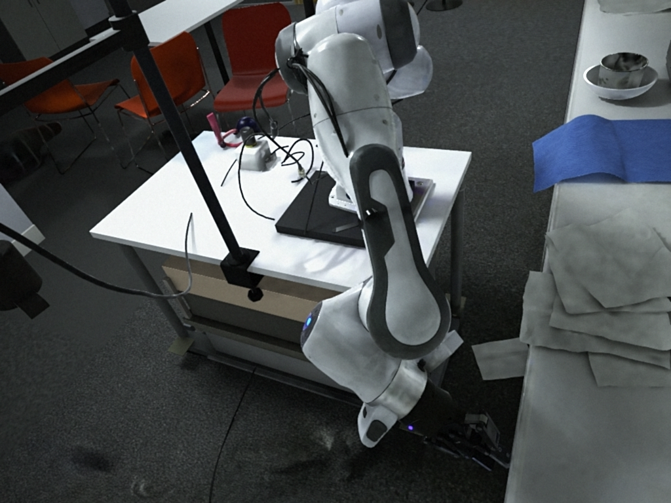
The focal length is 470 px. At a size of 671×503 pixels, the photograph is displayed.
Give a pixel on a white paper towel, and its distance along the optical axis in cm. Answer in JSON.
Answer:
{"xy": [647, 333], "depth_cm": 67.8}

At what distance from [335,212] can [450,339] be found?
24.50 inches

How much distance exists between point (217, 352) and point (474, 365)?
0.98 metres

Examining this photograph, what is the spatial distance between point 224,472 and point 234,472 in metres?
0.04

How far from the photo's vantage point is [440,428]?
63.8 cm

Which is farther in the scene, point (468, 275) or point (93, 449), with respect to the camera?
point (468, 275)

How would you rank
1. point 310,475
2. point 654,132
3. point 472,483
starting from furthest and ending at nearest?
point 310,475 > point 472,483 > point 654,132

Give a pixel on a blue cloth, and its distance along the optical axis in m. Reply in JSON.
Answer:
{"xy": [613, 147], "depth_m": 1.014}

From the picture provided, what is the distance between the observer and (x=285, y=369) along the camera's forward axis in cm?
170.6

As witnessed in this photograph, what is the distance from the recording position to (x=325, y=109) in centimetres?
57.8

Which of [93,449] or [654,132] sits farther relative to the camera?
[93,449]

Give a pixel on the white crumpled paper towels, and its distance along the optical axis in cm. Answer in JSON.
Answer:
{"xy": [619, 261], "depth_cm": 78.4}

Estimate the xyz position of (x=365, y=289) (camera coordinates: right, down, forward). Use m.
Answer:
(0.040, 0.050, 0.618)

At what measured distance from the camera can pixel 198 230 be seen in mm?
1322

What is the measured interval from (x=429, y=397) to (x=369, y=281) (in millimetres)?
179

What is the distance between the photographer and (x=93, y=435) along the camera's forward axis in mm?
1767

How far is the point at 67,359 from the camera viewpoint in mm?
2066

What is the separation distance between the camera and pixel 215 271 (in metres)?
1.46

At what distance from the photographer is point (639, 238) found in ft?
2.62

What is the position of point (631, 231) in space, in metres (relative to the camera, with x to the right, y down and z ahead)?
(0.514, -0.035, 0.813)
